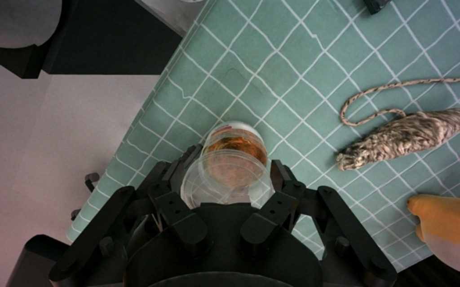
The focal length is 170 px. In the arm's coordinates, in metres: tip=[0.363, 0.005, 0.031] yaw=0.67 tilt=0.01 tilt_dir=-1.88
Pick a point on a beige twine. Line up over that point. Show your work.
Beige twine: pixel (357, 95)
Spot straight below the gripper: (228, 146)
Offset right in the picture ≈ 0.170 m
Offset up in the picture ≈ 0.059 m
Picture right, in the arm's axes = (cos(yaw), sin(yaw)) = (cos(0.67), sin(0.67)) = (0.784, 0.621)
Picture up, in the arm's axes = (-sin(yaw), cos(yaw)) = (-0.621, 0.784)
Move = offset right × picture right + offset up × picture up = 0.170 × (0.784, 0.621) + 0.059 × (-0.621, 0.784) = (0.097, 0.152) m
Target = tip + move = (0.363, 0.005) + (0.097, 0.152) = (0.460, 0.157) m
Distance to move = √(0.097² + 0.152²) = 0.180 m
Lined up before the move (within 0.02 m)? 0.180 ≥ 0.02, so no
